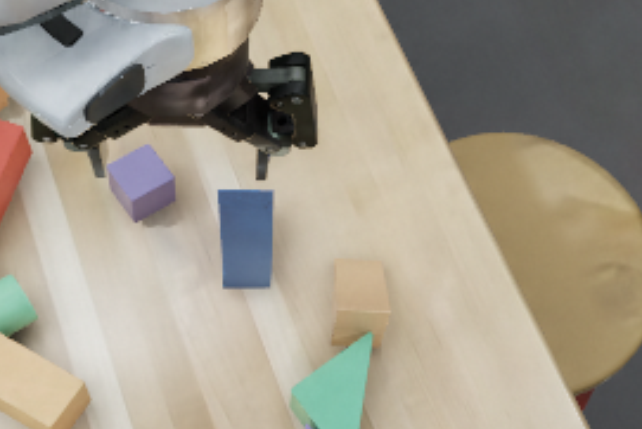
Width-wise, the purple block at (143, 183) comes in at 4.8 centimeters.
